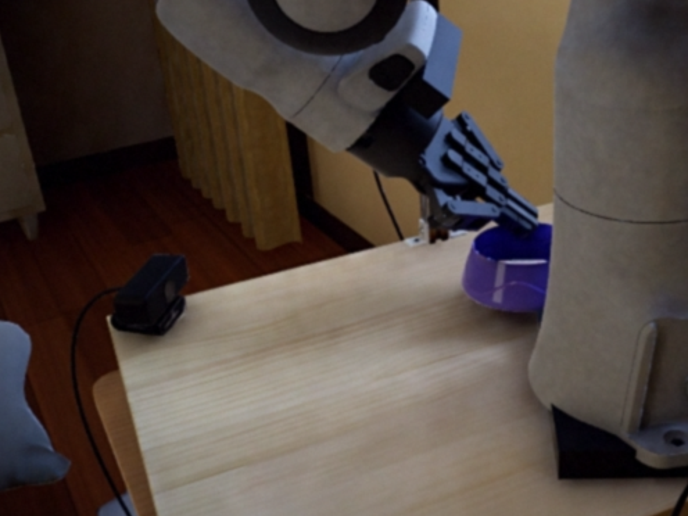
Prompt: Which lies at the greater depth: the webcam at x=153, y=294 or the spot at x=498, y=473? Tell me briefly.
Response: the webcam at x=153, y=294

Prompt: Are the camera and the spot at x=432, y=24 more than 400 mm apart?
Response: yes

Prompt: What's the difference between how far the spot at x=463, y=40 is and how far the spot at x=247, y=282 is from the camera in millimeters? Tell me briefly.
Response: By about 808 mm.

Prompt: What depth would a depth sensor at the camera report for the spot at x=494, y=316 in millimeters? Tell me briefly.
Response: Roughly 713 mm from the viewpoint.

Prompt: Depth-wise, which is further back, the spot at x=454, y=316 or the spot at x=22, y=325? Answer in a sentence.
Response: The spot at x=22, y=325 is the more distant one.

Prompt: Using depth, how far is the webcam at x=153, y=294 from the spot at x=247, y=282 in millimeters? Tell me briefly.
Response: Close to 114 mm.

